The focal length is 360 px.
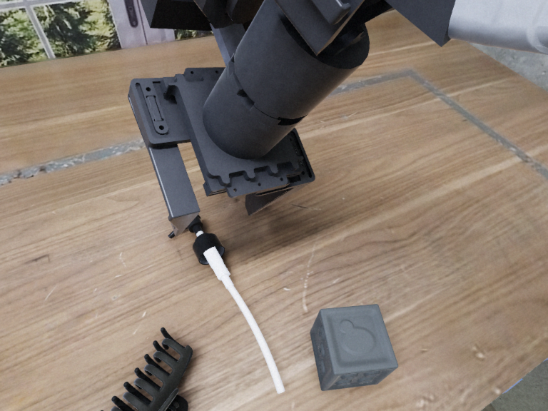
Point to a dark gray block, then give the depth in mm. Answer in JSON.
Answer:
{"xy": [364, 337], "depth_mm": 303}

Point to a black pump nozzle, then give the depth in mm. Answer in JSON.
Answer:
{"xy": [211, 247], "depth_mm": 381}

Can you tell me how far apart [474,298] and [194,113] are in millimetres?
354

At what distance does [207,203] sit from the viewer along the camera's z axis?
1.468 feet

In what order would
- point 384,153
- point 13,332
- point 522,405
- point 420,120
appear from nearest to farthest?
point 13,332, point 384,153, point 420,120, point 522,405

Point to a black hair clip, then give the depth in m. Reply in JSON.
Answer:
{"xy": [163, 395], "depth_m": 0.284}

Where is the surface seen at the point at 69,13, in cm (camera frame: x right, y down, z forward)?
(-33.1, -31.0, 58.4)

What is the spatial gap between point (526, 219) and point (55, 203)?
597 mm

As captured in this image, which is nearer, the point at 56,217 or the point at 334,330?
the point at 334,330

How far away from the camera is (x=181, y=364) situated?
0.991 ft

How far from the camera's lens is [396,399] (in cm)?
32.4

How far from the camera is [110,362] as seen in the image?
1.056 feet

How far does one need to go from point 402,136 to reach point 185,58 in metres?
0.41

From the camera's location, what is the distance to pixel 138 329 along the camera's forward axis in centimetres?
34.2

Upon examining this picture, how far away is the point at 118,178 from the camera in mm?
460

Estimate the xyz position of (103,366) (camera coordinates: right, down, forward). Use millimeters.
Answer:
(-151, 142, 319)

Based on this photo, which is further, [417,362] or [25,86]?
[25,86]

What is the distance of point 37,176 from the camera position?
17.72 inches

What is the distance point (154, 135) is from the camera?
24.6 cm

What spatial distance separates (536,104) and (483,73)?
11.8 centimetres
